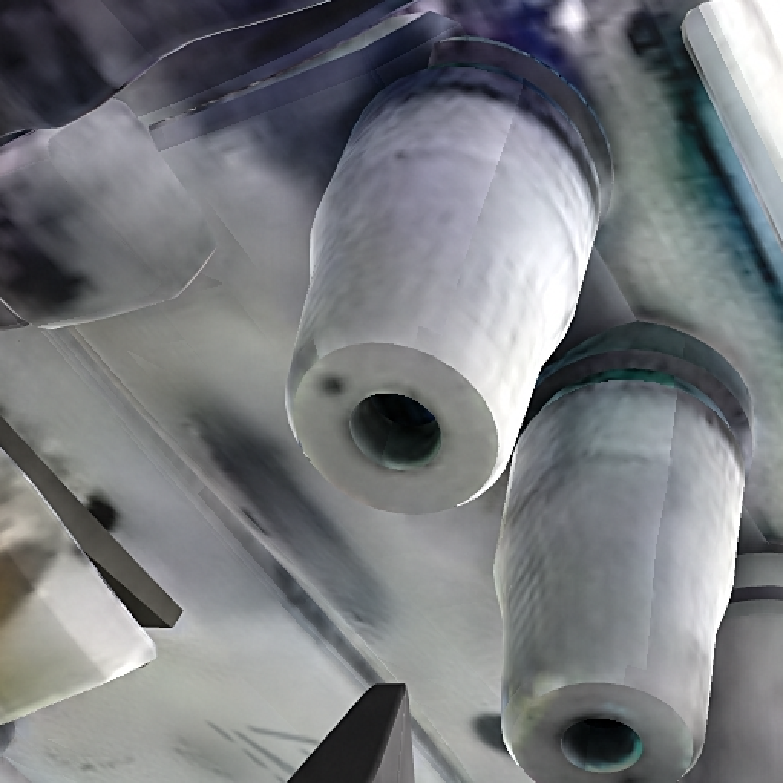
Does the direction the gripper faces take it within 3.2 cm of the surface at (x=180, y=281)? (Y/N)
N

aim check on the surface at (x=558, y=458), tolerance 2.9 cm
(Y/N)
Y

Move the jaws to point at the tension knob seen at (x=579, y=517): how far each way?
In the plane at right angles to the fingers, the tool must move to align with the tension knob seen at (x=579, y=517) by 0.3 cm to the left and 1.6 cm up.

